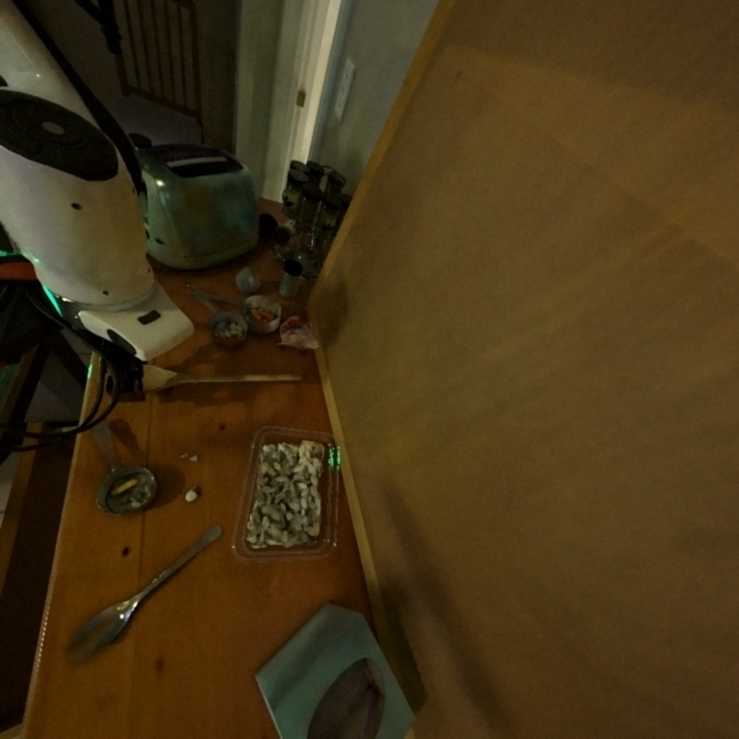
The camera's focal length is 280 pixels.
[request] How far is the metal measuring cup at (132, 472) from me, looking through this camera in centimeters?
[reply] 40.8
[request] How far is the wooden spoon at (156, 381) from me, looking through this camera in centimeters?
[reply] 45.4
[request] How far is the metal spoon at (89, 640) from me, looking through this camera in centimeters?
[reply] 31.1
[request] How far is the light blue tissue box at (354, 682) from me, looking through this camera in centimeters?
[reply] 34.2
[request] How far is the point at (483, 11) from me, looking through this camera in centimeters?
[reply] 28.7
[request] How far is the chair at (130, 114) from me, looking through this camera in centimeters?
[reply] 146.8
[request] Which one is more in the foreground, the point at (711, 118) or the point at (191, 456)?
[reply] point at (711, 118)
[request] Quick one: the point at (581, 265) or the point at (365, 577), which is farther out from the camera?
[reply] point at (365, 577)
